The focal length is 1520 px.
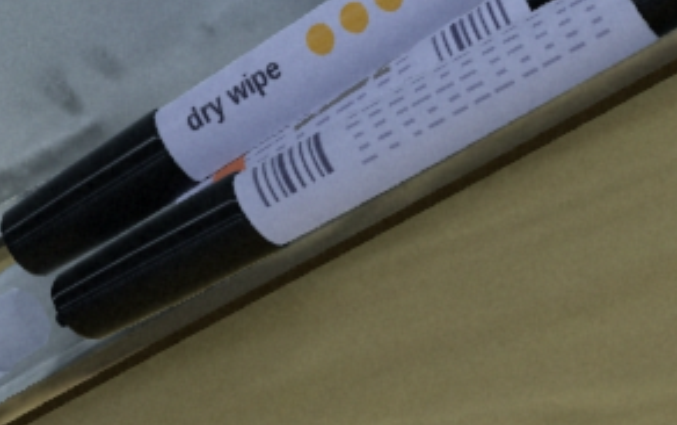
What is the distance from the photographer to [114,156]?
1.005 ft

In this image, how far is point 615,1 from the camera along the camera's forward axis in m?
0.267

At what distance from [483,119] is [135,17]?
0.125 m

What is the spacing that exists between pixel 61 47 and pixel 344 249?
0.401 feet

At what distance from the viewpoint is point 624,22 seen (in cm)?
26.7

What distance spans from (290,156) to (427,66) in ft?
0.105

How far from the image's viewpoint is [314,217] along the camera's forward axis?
0.936 ft

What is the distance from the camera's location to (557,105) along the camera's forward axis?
27.5 cm

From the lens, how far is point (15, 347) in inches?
13.02

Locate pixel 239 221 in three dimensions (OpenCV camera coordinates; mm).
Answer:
(-18, 2, 284)

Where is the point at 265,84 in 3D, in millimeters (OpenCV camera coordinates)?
(-14, -25, 299)

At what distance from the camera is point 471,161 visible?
281mm

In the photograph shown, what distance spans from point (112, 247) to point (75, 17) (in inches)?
3.95

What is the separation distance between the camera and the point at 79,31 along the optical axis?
1.235 feet

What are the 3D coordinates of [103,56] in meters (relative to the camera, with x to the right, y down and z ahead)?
(-0.058, -0.039, 0.378)

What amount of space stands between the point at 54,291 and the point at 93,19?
10.0 centimetres

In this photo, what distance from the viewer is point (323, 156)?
0.920 ft

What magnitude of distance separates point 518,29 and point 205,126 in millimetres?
67
